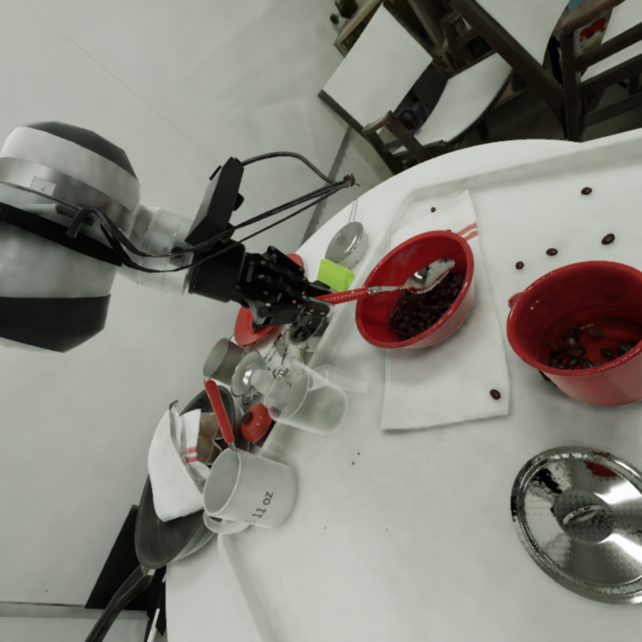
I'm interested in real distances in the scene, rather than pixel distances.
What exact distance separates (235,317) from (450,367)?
2.710 feet

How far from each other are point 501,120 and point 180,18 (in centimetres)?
149.8

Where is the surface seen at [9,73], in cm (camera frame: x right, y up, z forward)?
(-72.9, 58.0, 80.6)

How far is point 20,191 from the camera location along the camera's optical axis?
239 mm

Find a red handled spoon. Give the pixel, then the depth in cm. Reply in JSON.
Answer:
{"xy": [427, 281], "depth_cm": 42.6}

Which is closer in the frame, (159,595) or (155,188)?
(159,595)

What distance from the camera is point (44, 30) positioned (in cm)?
86.4

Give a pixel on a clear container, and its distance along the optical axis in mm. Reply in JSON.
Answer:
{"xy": [298, 404], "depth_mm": 496}

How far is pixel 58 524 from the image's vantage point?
0.75 metres

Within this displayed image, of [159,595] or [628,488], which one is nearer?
[628,488]

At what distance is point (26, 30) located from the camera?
839 mm

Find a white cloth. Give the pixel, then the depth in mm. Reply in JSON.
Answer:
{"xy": [170, 486], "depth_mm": 627}

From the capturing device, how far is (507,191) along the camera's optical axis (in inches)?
18.01

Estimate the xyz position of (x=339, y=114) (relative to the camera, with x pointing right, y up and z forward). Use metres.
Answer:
(0.082, 0.902, 1.501)

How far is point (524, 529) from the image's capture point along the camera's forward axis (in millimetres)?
268

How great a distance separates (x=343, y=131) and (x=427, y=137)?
0.40 metres

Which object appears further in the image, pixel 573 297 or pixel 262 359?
pixel 262 359

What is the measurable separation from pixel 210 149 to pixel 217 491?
1.05 metres

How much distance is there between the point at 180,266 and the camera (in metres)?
0.36

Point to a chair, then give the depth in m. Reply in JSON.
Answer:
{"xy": [369, 68], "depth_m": 1.494}

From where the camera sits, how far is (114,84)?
956 mm
